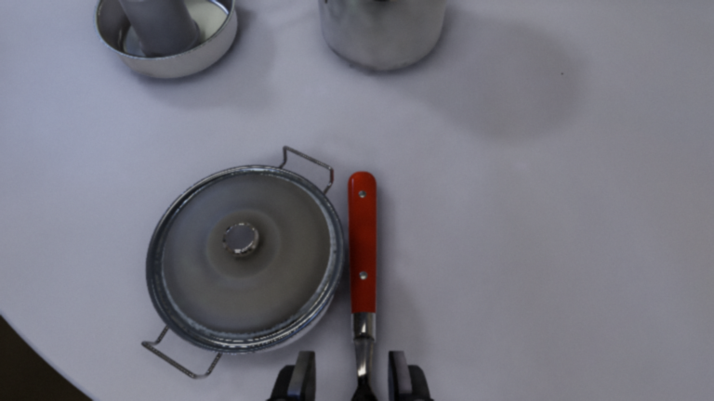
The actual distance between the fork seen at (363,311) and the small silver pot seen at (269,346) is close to 6 centimeters.
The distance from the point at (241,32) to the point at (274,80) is 5 centimeters.
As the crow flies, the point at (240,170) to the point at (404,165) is 10 centimeters.
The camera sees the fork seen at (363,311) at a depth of 25 centimeters.
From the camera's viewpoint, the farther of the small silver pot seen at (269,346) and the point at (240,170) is the point at (240,170).
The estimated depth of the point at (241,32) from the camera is 35 centimeters.
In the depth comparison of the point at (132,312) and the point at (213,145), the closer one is the point at (132,312).
